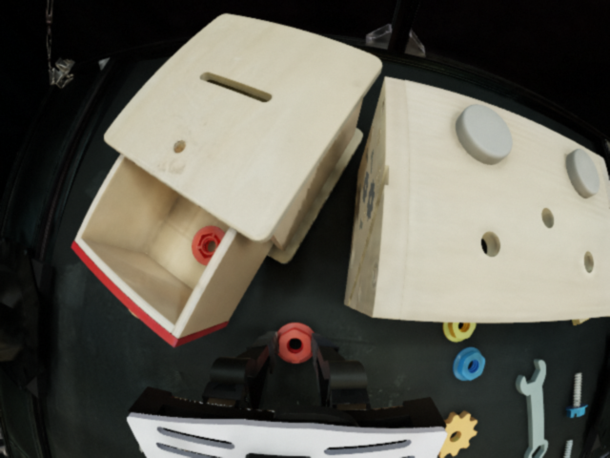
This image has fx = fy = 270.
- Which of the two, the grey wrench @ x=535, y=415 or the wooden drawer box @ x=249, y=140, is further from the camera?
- The grey wrench
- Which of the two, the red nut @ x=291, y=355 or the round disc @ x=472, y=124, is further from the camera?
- The red nut
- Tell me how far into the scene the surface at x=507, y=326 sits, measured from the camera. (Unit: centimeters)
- Approximately 21.3 cm
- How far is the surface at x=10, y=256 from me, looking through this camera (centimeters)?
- Approximately 21.0 cm
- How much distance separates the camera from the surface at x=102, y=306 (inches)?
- Approximately 9.0 in
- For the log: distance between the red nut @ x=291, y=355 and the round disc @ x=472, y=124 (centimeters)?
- Approximately 19.6 cm
